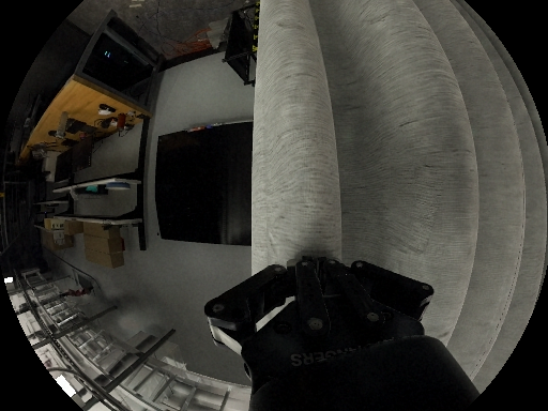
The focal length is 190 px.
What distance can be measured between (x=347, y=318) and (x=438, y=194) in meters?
0.137

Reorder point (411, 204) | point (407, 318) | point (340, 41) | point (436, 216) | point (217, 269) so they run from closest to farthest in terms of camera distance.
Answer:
point (407, 318)
point (436, 216)
point (411, 204)
point (340, 41)
point (217, 269)

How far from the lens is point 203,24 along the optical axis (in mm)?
1080

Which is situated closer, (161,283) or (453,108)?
(453,108)

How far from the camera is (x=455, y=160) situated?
111 mm

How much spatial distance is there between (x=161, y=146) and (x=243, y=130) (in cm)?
78.3

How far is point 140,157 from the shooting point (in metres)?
1.363

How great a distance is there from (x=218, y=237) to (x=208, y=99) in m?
1.130

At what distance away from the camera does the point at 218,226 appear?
4.405 ft

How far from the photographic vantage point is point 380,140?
19.1 centimetres

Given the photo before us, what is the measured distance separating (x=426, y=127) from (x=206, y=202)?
1386 millimetres

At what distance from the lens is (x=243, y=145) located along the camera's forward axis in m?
1.298

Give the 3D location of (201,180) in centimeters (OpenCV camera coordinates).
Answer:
(-53.8, -18.7, 136.2)

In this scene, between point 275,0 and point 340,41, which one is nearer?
point 275,0

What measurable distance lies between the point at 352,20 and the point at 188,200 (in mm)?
1453

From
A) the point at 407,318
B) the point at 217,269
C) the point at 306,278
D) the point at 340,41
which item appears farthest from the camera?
the point at 217,269

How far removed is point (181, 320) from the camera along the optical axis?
4.740 ft

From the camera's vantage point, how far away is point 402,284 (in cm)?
8.8

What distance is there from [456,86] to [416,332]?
0.215 m

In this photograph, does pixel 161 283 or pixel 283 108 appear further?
pixel 161 283

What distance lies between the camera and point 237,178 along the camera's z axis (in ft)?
4.299

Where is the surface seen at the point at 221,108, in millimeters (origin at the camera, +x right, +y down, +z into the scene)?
(-421, -770, 1363)

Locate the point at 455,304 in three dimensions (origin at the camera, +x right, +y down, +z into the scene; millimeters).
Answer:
(171, 93, 106)
